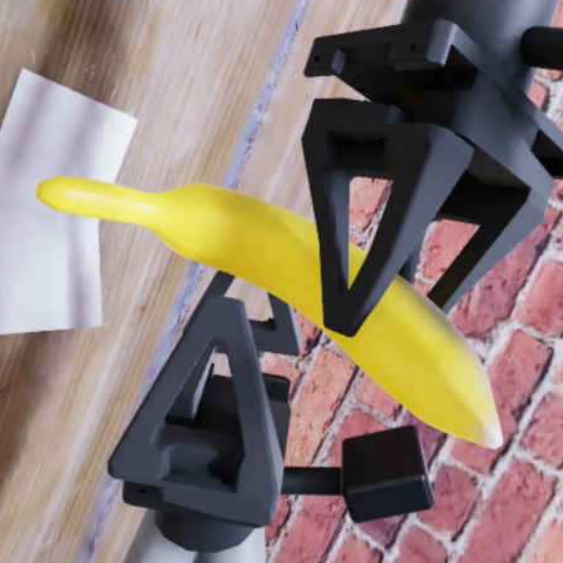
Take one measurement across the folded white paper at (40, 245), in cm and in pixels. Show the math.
Real size ≈ 14.8 cm
Endpoints: (26, 331), (68, 88)
Size in the image = sqrt((68 - 26)^2 + (331 - 88)^2) = 247 px
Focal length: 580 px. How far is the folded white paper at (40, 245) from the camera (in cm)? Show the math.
Distance = focal length * real size / size in the image = 580 * 14.8 / 247 = 34.8 cm
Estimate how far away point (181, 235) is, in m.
0.23
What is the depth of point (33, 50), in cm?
31.5
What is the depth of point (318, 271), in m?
0.23
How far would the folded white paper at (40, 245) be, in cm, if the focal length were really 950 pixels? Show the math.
Distance = focal length * real size / size in the image = 950 * 14.8 / 247 = 56.9 cm
